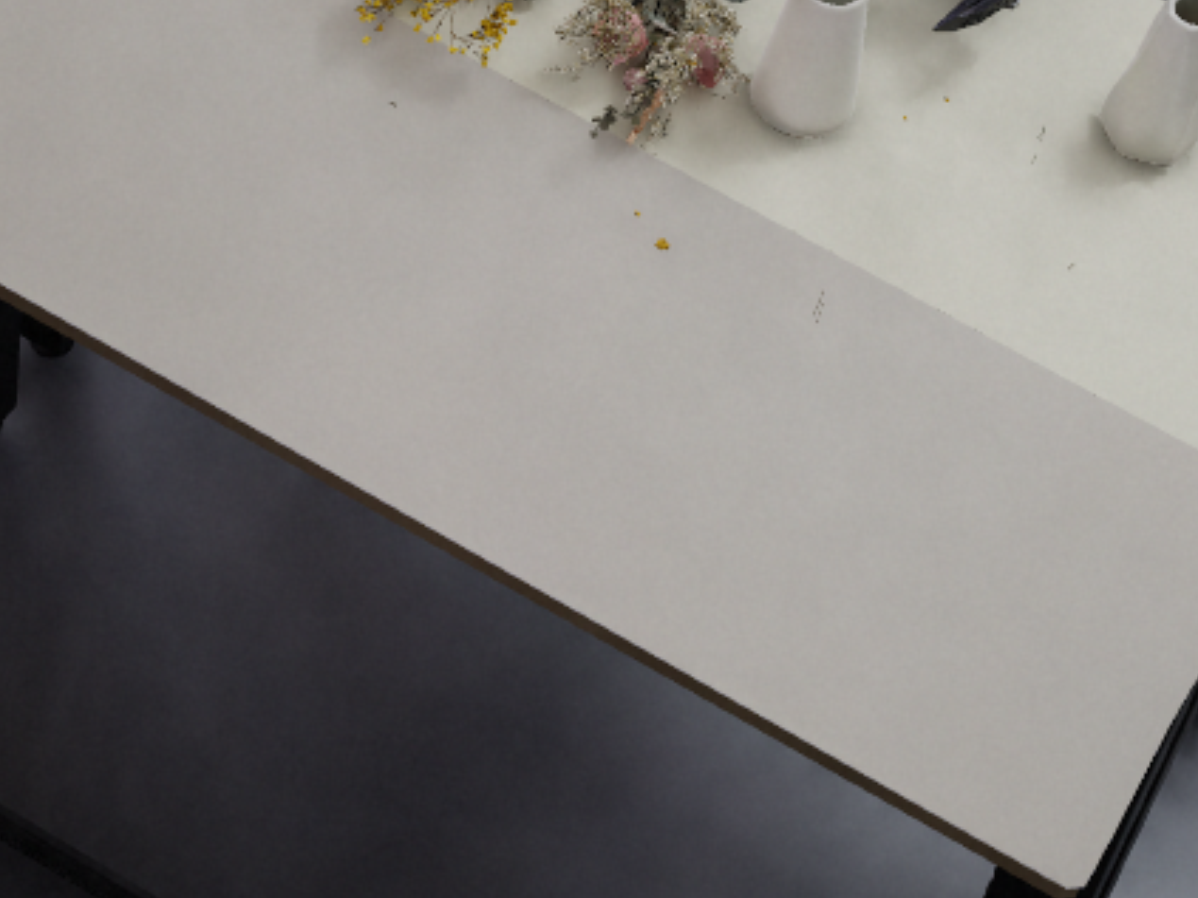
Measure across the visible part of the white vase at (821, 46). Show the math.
True size ≈ 7.2 cm
Opposite edges: (767, 39), (860, 52)
Apparent size = √((860 - 767)² + (52 - 39)²) = 94 px
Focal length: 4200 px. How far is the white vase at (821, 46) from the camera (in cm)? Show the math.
Distance = focal length · true size / apparent size = 4200 · 7.2 / 94 = 321.7 cm
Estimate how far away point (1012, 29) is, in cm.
333.7
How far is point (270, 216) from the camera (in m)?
3.10
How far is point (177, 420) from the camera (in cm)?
391.9
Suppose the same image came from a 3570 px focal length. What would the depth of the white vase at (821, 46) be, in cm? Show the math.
Distance = focal length · true size / apparent size = 3570 · 7.2 / 94 = 273.4 cm
